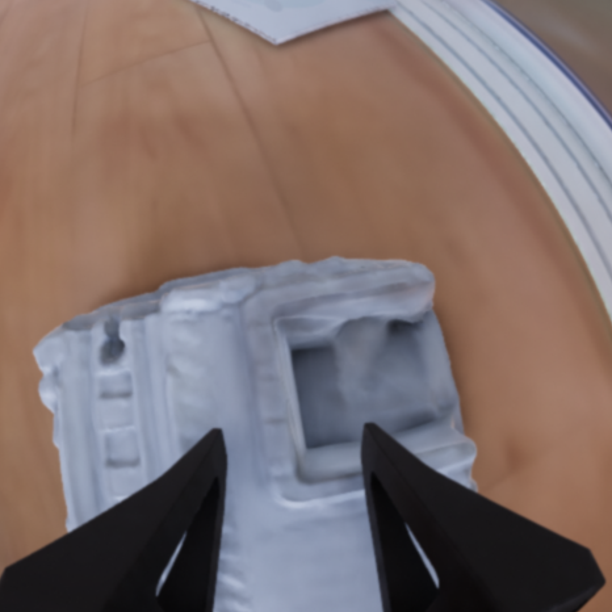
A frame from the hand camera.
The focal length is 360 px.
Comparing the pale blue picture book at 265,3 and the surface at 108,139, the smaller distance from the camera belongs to the surface at 108,139.
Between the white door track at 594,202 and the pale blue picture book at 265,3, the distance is 40.0cm.
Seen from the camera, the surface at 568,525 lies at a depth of 17.5cm.
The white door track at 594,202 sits 25.3cm from the camera.
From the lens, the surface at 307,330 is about 15.9cm away.
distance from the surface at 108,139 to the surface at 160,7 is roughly 26.2cm
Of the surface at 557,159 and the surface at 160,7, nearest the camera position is the surface at 557,159.
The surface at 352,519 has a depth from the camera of 11.2cm.
